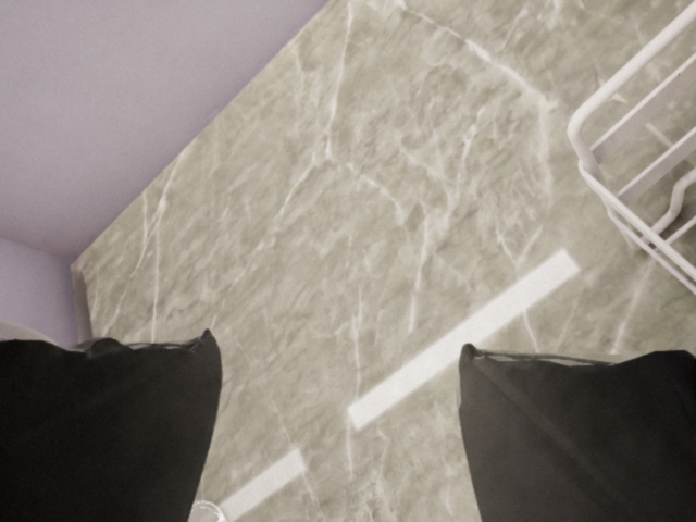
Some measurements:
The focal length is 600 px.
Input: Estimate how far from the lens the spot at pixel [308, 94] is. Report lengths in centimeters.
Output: 54.9 cm.
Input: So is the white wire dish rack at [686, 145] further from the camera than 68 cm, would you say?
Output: No.
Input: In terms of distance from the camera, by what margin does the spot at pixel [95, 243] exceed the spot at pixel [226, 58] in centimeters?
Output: 9.6 cm.
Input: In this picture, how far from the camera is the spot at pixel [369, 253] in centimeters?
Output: 44.8 cm.
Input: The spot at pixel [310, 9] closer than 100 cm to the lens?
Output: Yes.
